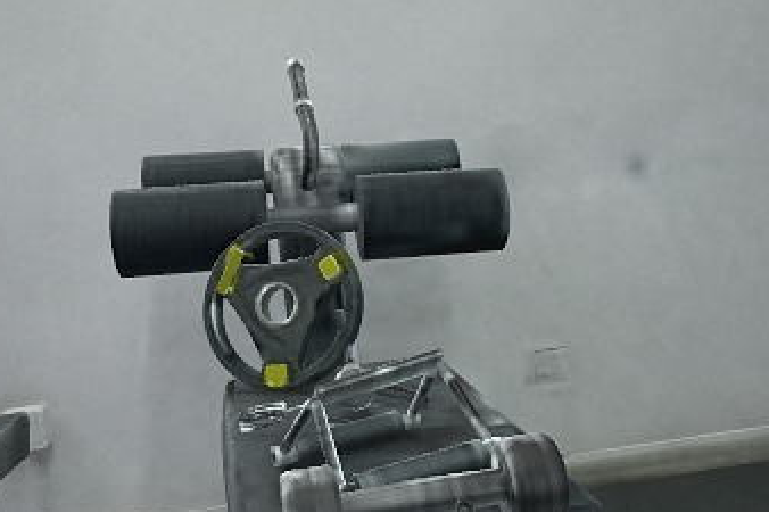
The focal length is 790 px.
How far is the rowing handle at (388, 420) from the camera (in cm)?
83.1
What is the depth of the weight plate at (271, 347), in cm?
118.3
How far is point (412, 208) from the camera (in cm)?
128.0
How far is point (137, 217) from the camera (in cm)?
123.5
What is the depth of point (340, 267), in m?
1.161
